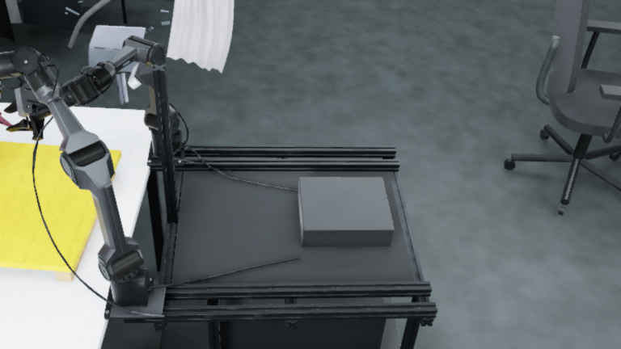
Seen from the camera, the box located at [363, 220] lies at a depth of 2.00 meters.
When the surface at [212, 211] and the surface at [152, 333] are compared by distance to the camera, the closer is the surface at [212, 211].
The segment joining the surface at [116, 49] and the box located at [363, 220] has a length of 2.04 meters.
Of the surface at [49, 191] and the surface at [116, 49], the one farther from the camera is the surface at [116, 49].
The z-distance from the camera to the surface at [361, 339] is 2.14 meters.
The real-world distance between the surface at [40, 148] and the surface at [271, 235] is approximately 0.76 meters.
